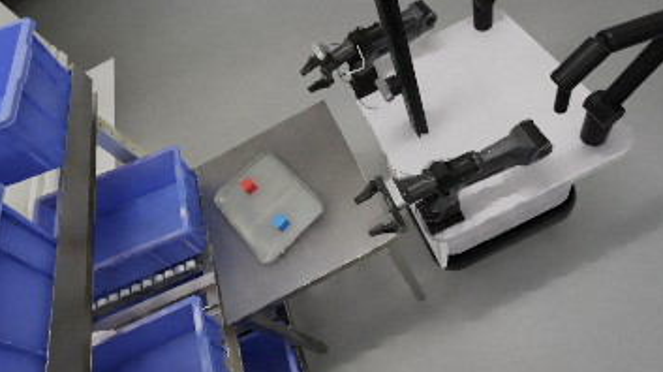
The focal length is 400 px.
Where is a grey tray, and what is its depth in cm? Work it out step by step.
Pixel: (262, 203)
Opposite edges: (238, 234), (296, 176)
Apparent span = √((296 − 238)² + (234 − 176)²) = 82 px
Actual span ≈ 25.9 cm
Distance from the camera = focal length × actual span / apparent span = 400 × 25.9 / 82 = 126.3 cm
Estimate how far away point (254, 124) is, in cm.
265.3
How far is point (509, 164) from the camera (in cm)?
105.5
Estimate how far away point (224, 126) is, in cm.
272.0
